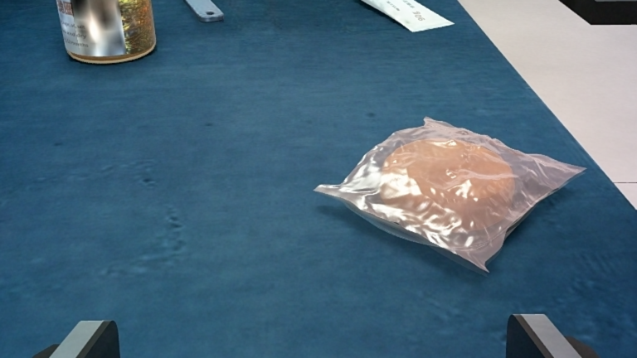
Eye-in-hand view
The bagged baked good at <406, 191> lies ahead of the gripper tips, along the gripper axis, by 8 in.
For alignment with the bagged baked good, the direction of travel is right.
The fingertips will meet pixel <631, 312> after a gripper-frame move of 6 in right, 2 in down and 6 in forward.
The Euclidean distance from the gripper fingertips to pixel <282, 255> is 7 in.
